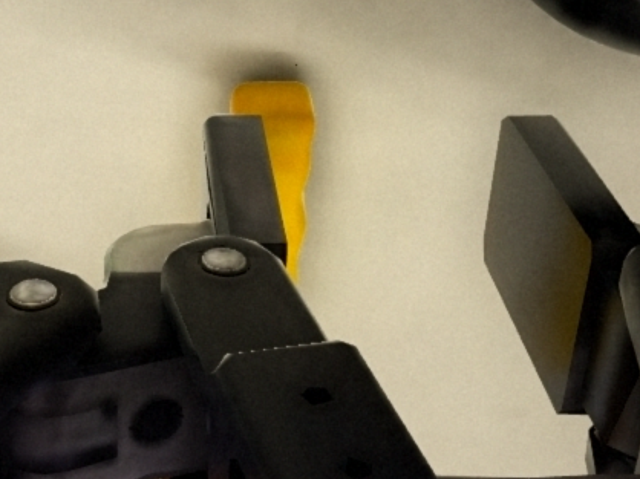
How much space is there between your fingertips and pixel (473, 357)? 7.1 centimeters.
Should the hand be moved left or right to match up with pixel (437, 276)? Right.
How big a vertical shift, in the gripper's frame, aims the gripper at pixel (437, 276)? Down: 3.3 centimeters.
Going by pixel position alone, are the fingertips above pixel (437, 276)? Yes.
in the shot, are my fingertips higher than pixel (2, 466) Yes.
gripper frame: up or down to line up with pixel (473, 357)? Down.
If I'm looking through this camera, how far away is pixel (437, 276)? 22.2 centimeters.
